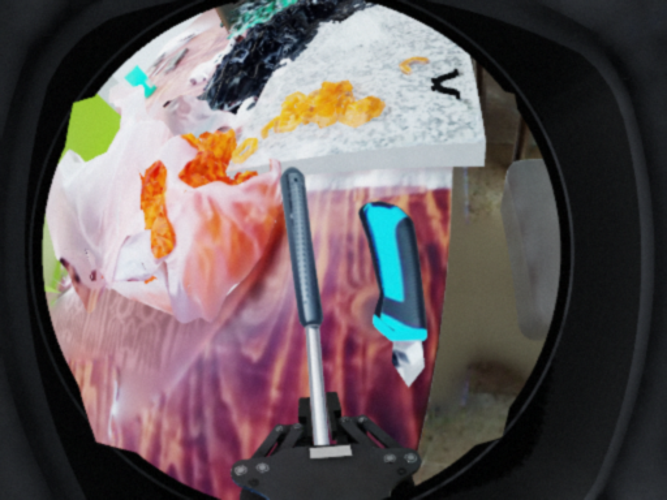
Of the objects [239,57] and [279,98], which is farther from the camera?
[239,57]

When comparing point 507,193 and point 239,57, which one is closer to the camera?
point 239,57

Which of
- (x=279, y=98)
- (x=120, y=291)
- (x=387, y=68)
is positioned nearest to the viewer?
(x=120, y=291)

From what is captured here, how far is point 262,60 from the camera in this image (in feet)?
1.530

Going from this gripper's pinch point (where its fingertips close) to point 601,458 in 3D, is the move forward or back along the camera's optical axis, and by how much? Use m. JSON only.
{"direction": "back", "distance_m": 0.174}

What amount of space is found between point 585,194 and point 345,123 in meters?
0.333

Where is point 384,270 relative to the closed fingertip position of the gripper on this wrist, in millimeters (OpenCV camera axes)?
(53, -83, 66)

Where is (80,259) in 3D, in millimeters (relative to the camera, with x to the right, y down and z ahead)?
(-326, 13, 302)

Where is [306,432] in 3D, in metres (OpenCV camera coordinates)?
(-0.015, 0.105, 0.154)

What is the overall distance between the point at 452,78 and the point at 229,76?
0.384 metres

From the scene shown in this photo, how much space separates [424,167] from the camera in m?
0.299

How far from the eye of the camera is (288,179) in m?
0.259

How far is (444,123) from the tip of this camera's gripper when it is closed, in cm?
26.9

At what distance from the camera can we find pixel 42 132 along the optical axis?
10 mm

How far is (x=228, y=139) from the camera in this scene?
1.282ft

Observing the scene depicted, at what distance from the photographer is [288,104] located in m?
0.359

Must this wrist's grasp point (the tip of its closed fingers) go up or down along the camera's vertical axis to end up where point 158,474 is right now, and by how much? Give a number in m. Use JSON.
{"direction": "up", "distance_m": 0.089}

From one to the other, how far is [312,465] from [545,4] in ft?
0.525

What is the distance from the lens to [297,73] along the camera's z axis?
418mm

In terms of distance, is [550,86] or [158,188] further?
[158,188]

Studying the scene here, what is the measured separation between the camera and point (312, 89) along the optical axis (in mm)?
381

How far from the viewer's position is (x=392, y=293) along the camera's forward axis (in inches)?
9.54

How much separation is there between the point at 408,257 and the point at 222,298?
183mm

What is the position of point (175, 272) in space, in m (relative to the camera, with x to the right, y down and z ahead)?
(-0.140, 0.020, 0.248)

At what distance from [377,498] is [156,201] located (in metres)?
0.336

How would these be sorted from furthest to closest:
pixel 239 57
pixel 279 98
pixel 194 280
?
1. pixel 239 57
2. pixel 279 98
3. pixel 194 280

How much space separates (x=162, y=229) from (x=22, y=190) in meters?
0.326
